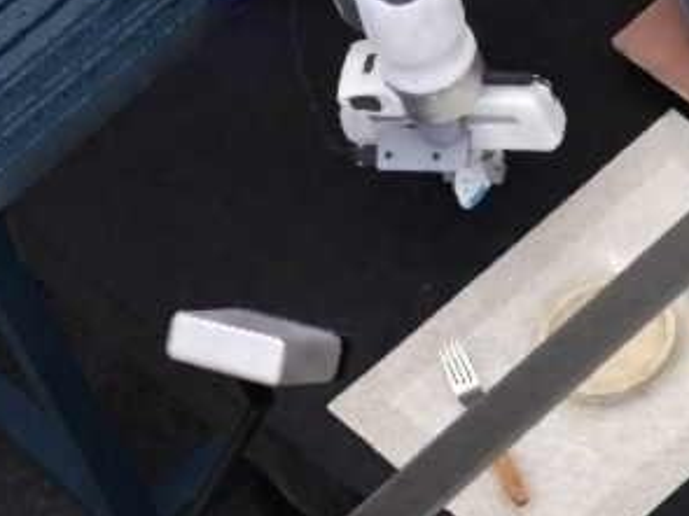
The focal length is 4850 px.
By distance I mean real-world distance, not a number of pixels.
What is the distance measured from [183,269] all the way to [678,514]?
576mm

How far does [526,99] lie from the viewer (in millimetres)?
4289

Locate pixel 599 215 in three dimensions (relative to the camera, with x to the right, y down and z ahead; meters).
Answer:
(0.234, -0.039, 4.456)

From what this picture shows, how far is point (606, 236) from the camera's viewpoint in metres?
4.440

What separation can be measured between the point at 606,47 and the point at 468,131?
0.292 m

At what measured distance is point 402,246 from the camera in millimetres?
4495

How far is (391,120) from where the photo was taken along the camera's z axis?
4.356 meters

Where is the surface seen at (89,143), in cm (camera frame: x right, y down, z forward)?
(-24.4, -11.0, 466.3)

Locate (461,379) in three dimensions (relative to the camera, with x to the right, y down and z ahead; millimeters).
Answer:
(106, 110, 4379)

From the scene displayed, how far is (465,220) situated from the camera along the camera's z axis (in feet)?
14.744

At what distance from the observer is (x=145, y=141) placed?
15.245 feet

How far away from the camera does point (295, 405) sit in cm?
442.1

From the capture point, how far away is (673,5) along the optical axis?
452.5 centimetres

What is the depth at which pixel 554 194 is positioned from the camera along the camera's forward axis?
4.485 m
